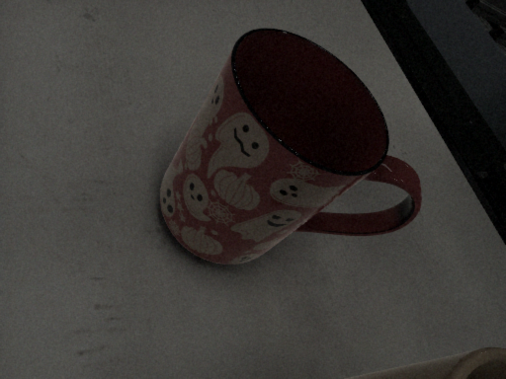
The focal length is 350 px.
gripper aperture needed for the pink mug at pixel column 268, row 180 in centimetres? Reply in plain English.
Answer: Approximately 11.9 cm.
